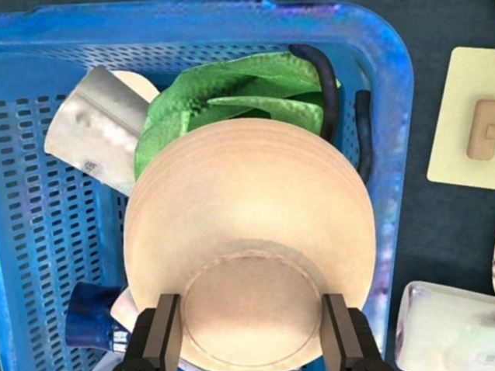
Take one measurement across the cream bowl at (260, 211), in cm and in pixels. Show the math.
True size ≈ 10.1 cm
Edge pixels: (123, 247), (375, 247)
Size in the image = 375 − 123 = 252 px
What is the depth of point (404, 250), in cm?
36.4
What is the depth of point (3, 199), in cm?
33.3
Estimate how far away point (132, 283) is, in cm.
20.0
